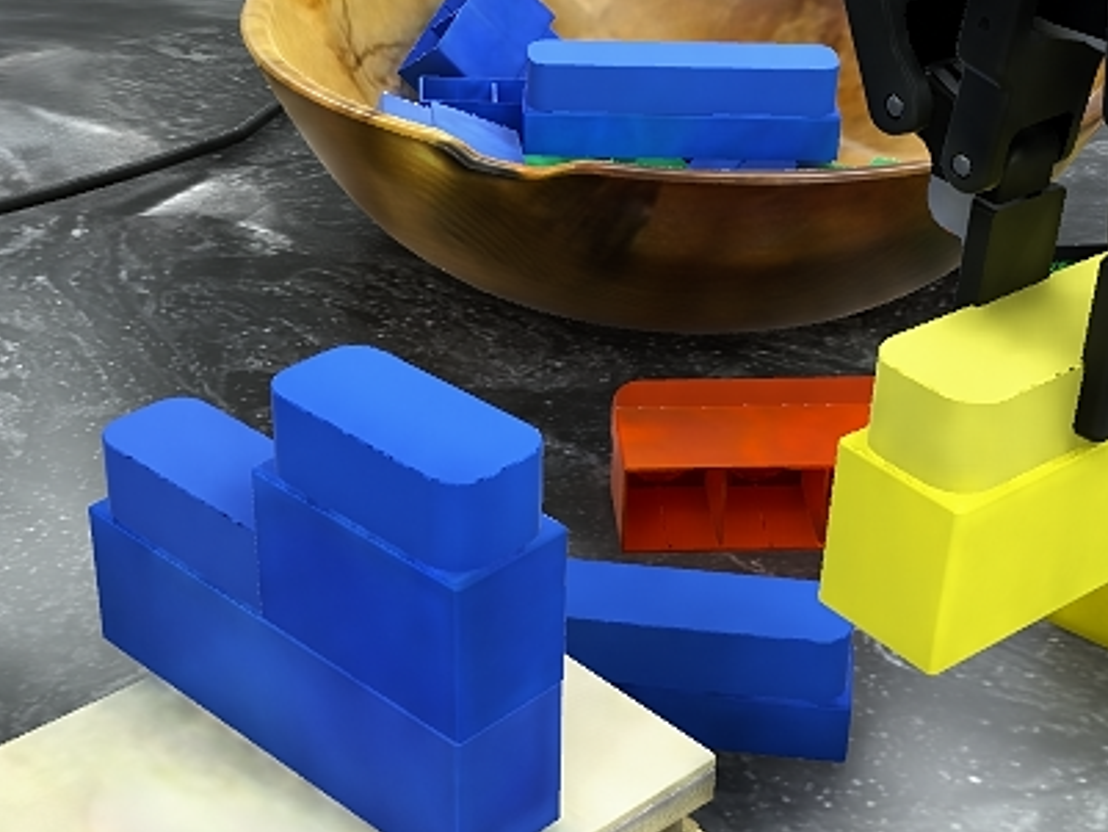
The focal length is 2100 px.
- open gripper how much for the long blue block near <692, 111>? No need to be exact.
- around 5 cm
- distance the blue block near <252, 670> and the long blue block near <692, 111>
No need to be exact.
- around 42 cm
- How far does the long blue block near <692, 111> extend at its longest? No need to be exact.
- around 12 cm
